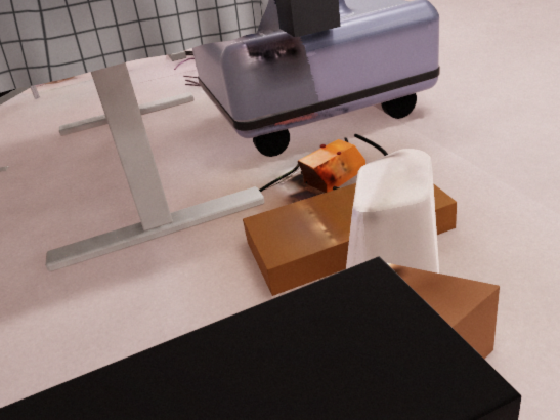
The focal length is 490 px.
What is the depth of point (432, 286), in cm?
81.5
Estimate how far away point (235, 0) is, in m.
0.930
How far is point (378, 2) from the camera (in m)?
1.703
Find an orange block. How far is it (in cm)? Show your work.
Pixel: (330, 173)
Edges: (304, 183), (357, 147)
Size in pixels = √((357 − 304)² + (183 − 147)²) = 64 px
True size ≈ 18.8 cm
Depth = focal length × true size ÷ size in pixels = 490 × 18.8 ÷ 64 = 143.9 cm
